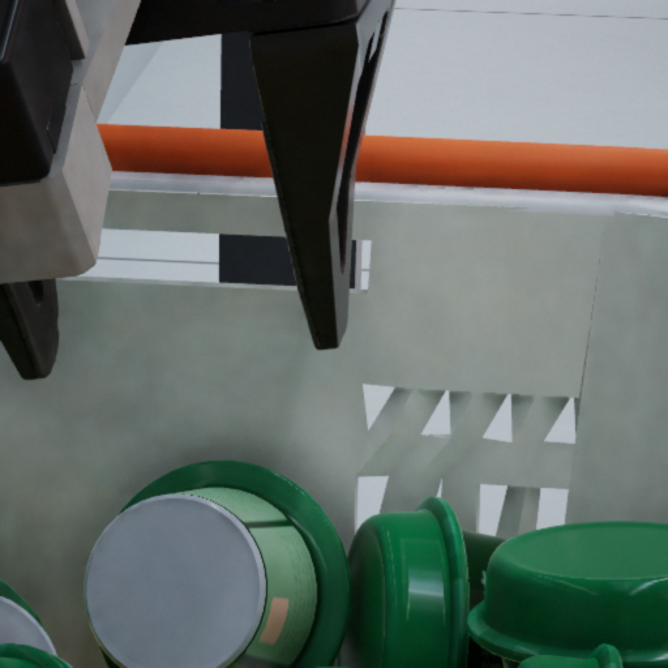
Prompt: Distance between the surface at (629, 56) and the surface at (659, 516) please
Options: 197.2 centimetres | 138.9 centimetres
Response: 138.9 centimetres

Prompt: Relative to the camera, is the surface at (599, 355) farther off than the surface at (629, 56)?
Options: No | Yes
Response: No

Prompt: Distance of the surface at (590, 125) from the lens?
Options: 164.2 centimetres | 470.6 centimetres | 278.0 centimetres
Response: 164.2 centimetres

